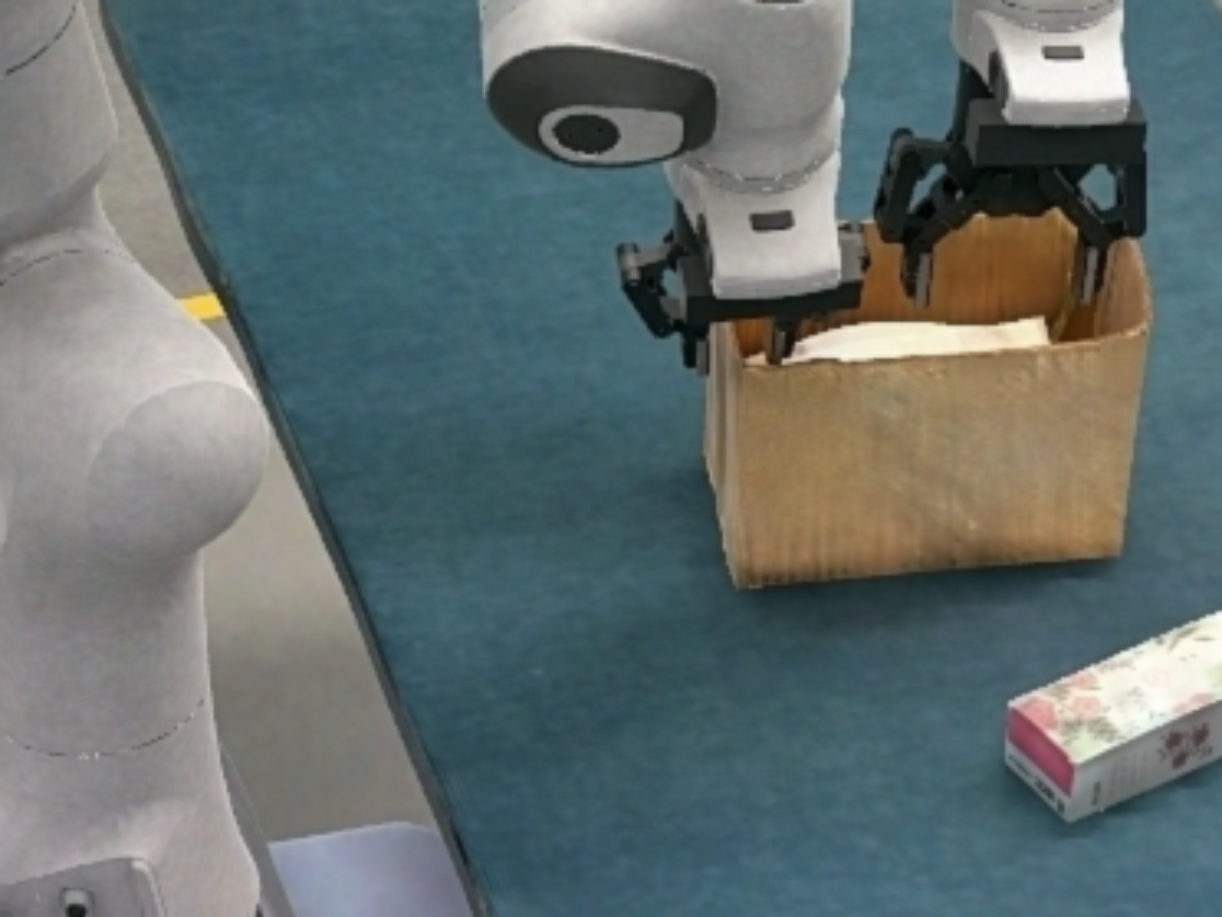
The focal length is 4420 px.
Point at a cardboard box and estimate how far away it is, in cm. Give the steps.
Pixel: (842, 442)
Edges: (709, 481), (1139, 392)
Size in the image = sqrt((1139 - 709)^2 + (481 - 392)^2) = 439 px
Real size ≈ 24.7 cm
Depth = focal length * real size / size in the image = 4420 * 24.7 / 439 = 248.7 cm
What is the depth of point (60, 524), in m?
1.96
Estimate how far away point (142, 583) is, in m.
2.03
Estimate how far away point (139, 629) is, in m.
2.06
